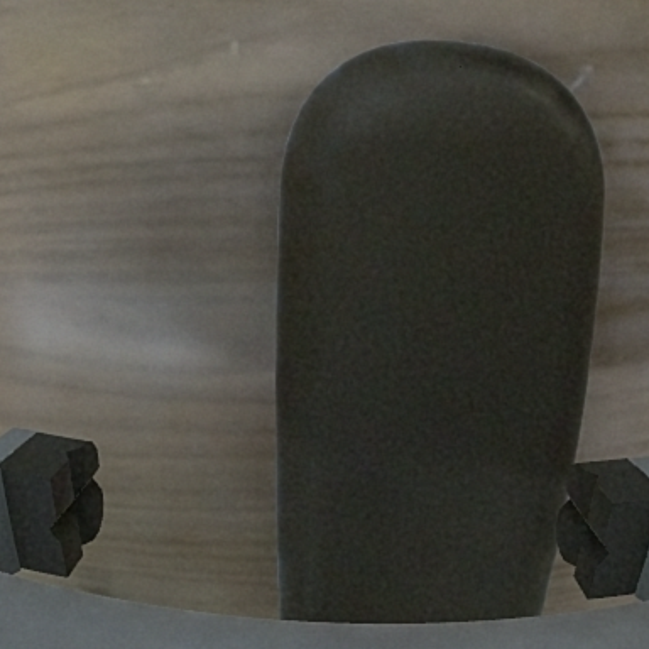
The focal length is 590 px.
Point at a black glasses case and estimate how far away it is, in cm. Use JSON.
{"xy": [441, 299], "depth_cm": 10.1}
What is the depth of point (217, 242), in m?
0.134
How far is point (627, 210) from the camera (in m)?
0.136
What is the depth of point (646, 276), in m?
0.138
